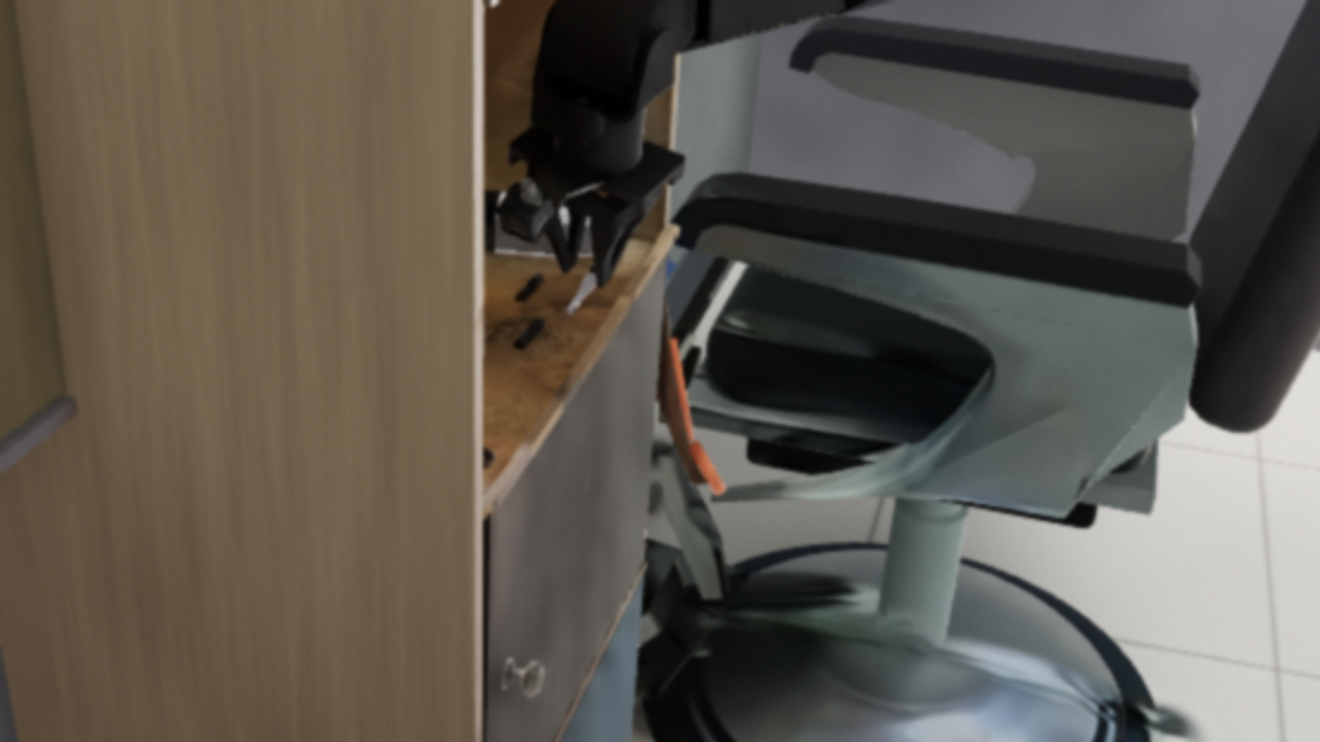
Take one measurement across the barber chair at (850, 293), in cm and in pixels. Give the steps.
Physical size ≈ 51.8 cm
Opposite edges: (675, 214), (1164, 434)
Size in pixels = sqrt((1164 - 675)^2 + (434 - 214)^2) = 536 px
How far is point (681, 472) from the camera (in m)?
1.928
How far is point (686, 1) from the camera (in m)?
1.077
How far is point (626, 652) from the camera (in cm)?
139.7
